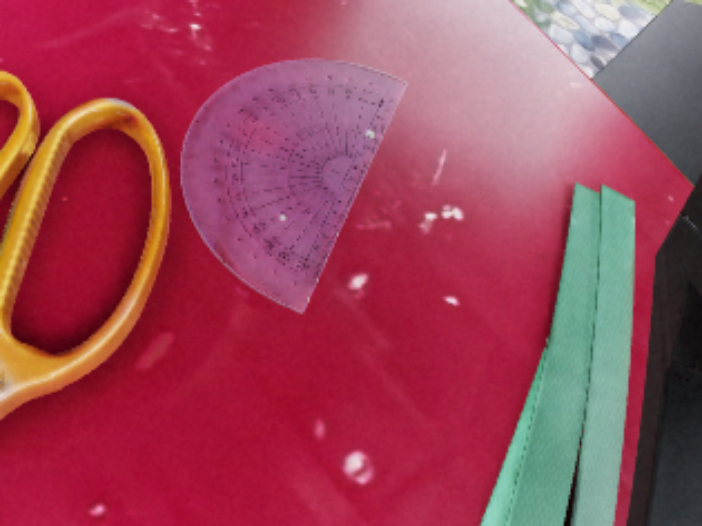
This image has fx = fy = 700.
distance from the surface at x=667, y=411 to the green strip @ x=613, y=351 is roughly 13.4 centimeters
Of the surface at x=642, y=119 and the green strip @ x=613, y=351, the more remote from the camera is the surface at x=642, y=119.
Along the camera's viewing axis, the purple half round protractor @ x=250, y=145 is 21.9 centimeters out.
